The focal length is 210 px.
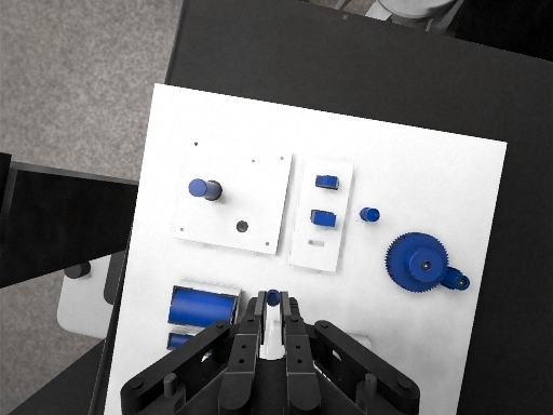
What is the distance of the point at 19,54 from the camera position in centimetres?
99.7

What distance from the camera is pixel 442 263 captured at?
21.3 centimetres

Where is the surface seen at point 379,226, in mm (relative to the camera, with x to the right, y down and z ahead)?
(112, 20, 233)

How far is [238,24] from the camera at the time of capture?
235 mm

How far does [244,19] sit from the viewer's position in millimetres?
235

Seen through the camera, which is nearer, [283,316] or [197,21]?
[283,316]

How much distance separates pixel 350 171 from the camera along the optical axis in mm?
223

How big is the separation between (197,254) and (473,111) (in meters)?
0.341

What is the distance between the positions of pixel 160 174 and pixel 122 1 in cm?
132.4

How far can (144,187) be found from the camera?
9.15 inches

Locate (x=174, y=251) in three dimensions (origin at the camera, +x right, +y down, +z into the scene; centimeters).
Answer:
(-11.1, 4.8, 23.4)

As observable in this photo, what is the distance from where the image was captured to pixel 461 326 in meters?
0.235

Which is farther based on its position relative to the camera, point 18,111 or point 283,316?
point 18,111

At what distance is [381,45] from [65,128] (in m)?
1.357

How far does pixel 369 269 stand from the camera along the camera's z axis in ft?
0.767

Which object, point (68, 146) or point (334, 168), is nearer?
point (334, 168)

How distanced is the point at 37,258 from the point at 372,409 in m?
0.403

